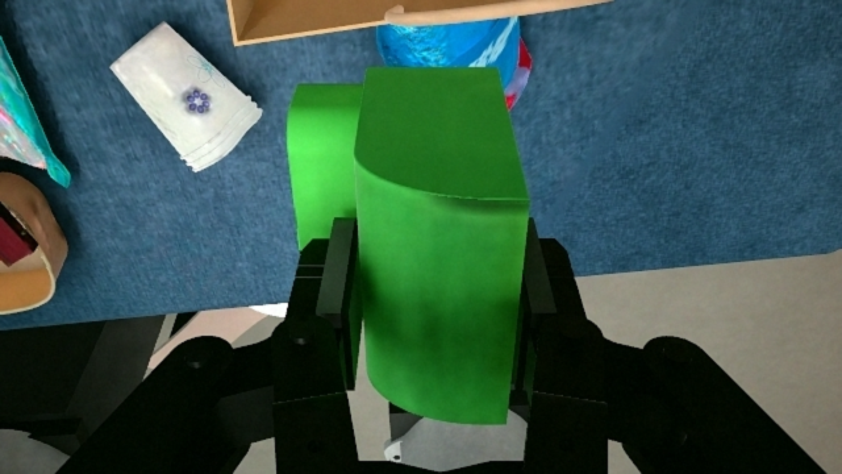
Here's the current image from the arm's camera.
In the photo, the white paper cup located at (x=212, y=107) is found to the left of the gripper.
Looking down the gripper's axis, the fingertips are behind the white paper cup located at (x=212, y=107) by 33.3 centimetres.
